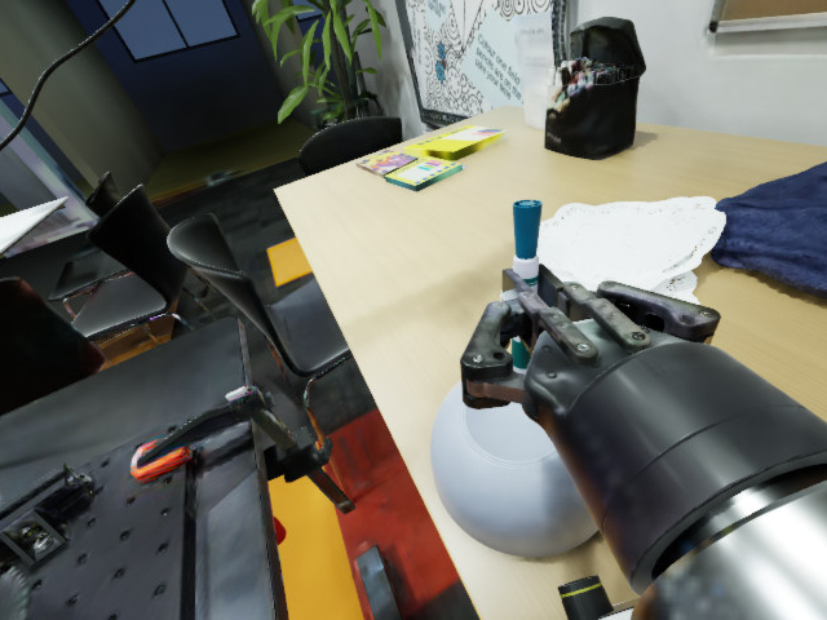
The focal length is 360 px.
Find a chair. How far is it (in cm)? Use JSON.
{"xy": [142, 247], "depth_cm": 119.8}
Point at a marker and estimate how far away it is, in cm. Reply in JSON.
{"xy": [527, 268], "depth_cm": 23.0}
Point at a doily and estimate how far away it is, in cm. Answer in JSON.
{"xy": [646, 237], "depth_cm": 54.3}
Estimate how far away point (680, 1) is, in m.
0.78
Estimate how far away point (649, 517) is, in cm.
9.4
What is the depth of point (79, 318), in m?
1.38
